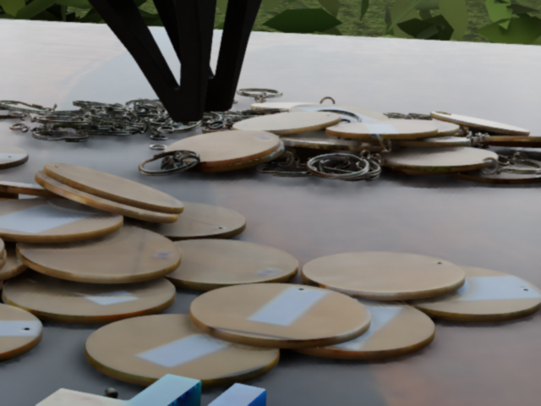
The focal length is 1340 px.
The camera is separated from the wooden tag near (106, 191) by 17.5 inches.
The direct distance between the key tag near (461, 155) and the wooden tag near (106, 191) works out to 7.8 inches.
The distance between the lens and the key tag near (461, 155) is 23.1 inches.
The silver key ring near (190, 153) appears at a camera distance of 22.3 inches.
The depth at the surface at (423, 61) is 37.5 inches.
The surface at (518, 47) is at a depth of 41.7 inches.
